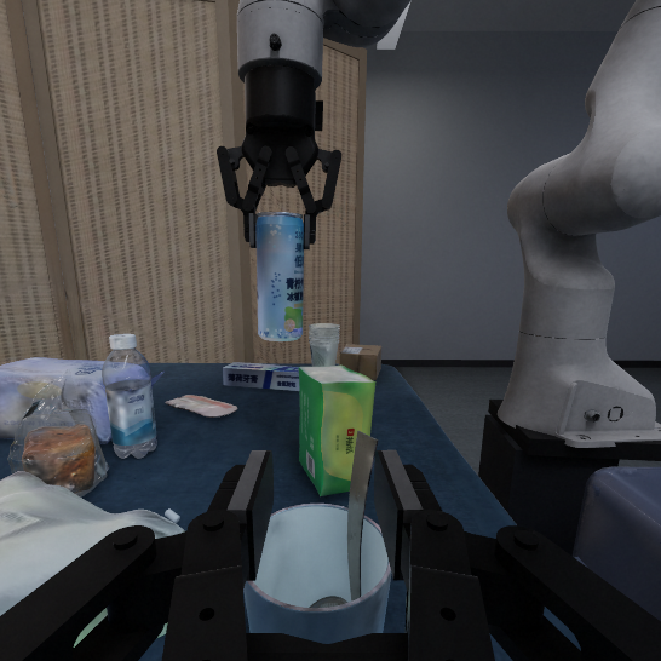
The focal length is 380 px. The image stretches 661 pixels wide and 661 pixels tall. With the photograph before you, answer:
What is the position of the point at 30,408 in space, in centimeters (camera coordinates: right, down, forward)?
(-34.5, 9.3, 42.5)

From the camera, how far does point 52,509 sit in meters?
0.30

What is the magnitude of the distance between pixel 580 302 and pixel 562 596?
1.784 feet

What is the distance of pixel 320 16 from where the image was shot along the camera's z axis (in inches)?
16.20

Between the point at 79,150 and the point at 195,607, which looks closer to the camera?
the point at 195,607

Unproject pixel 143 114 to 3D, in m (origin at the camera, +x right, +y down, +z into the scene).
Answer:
(-0.511, -0.574, 1.097)

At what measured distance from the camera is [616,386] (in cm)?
53.1

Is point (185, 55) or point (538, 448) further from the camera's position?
point (185, 55)

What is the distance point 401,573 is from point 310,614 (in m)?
0.09

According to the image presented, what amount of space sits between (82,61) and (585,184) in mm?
1219

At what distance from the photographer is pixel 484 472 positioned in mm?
663

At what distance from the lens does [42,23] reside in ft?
3.37

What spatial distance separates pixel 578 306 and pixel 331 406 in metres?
0.37

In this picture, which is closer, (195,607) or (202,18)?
(195,607)

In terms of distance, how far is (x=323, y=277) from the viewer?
140.4 cm

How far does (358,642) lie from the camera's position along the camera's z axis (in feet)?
0.20

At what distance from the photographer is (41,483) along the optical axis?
1.195ft
